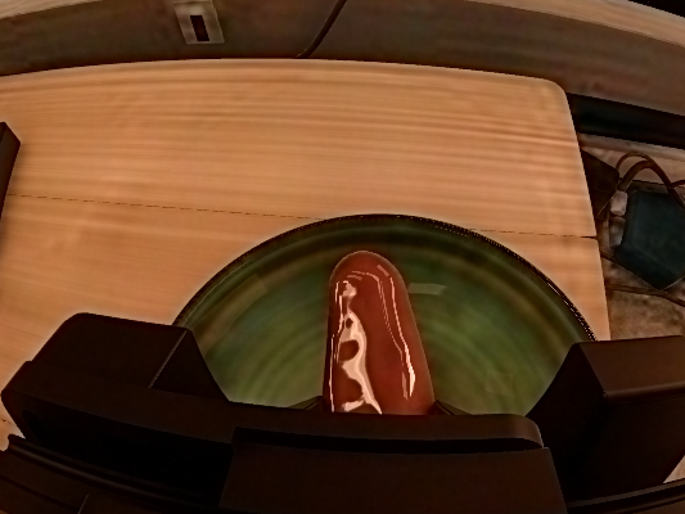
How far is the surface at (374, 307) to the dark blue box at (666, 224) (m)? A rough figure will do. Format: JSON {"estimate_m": 0.77}
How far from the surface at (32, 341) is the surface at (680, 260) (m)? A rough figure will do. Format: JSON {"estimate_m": 0.88}
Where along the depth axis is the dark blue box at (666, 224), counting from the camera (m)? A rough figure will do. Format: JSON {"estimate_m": 0.66}
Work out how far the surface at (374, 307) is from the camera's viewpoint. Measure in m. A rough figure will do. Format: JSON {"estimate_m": 0.15}
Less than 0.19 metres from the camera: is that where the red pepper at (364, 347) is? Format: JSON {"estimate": true}
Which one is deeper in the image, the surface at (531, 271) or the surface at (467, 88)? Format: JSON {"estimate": "surface at (467, 88)"}
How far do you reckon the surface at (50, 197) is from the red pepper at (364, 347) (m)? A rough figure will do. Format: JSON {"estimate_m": 0.27}
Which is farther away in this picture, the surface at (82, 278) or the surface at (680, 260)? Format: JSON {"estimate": "surface at (680, 260)"}
